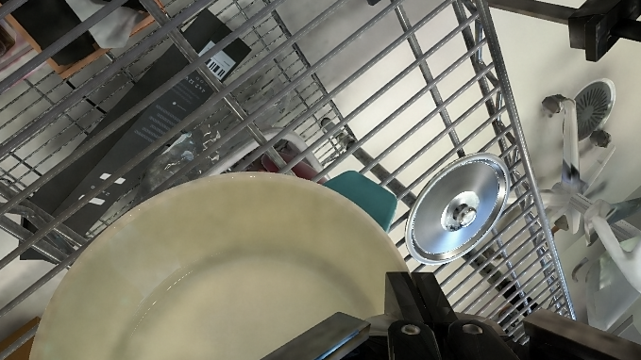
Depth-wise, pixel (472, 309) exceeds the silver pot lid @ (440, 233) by 1.575 meters.
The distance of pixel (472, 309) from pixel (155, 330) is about 1.905 meters.
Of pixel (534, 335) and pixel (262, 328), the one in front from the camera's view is pixel (534, 335).
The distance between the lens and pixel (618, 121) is 1.715 meters.
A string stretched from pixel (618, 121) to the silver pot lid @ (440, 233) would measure 1.725 meters.
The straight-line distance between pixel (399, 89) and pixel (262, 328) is 1.047 meters.
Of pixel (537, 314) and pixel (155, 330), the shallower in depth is pixel (537, 314).
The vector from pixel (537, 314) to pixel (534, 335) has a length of 0.007 meters.
